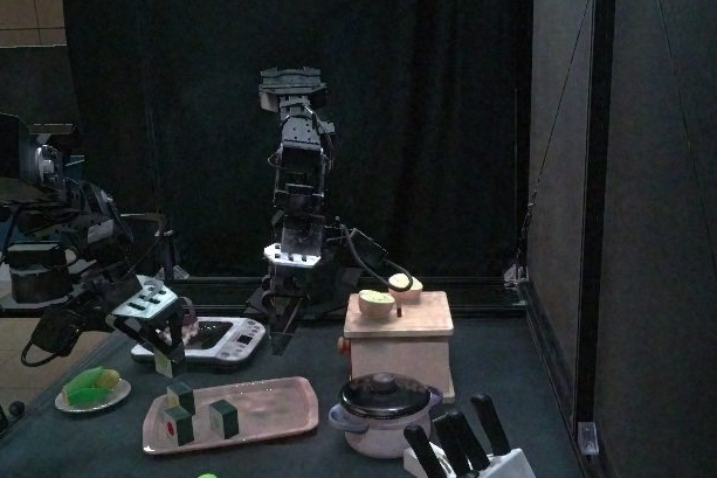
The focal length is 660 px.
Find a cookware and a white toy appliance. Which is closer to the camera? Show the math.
Cookware: at (359, 390), depth ≈ 80.4 cm
White toy appliance: at (216, 340), depth ≈ 105.3 cm
Comparison: 80.4 < 105.3
Answer: cookware
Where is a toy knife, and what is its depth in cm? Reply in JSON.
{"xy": [433, 465], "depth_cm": 55.6}
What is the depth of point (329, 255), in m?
1.261
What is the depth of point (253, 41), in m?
1.305
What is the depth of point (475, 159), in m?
1.317
